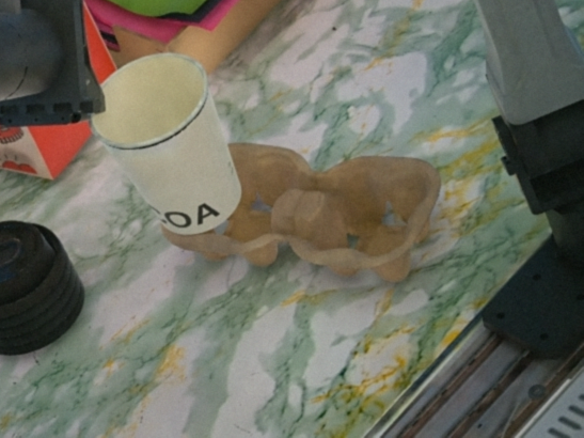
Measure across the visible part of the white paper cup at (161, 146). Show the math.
Physical span ~ 12.8 cm
Opposite edges: (135, 60), (188, 234)
Span in the image = sqrt((188 - 135)**2 + (234 - 60)**2) = 182 px
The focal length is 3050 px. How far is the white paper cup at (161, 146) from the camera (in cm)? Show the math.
Distance = focal length * physical span / span in the image = 3050 * 12.8 / 182 = 214.5 cm
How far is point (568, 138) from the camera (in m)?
2.06
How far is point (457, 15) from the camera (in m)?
2.37
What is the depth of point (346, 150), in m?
2.31
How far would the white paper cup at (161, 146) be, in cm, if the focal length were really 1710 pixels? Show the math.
Distance = focal length * physical span / span in the image = 1710 * 12.8 / 182 = 120.3 cm
